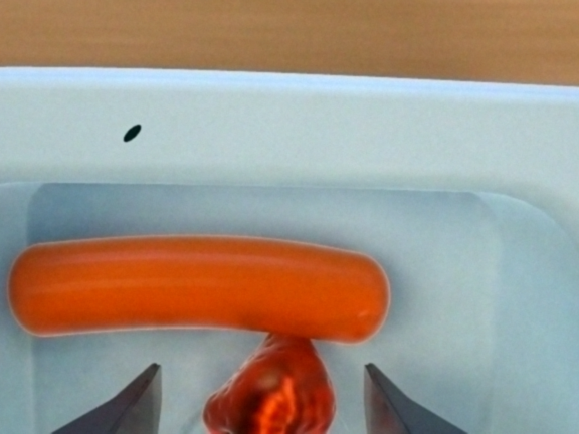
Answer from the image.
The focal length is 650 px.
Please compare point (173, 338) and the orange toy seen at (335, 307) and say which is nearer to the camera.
Should be the orange toy seen at (335, 307).
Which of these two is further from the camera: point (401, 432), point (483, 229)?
That's point (483, 229).
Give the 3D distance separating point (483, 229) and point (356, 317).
0.05 m or so.
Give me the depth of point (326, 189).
Roughly 0.20 m.
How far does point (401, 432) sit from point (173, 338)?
Around 0.09 m, point to point.
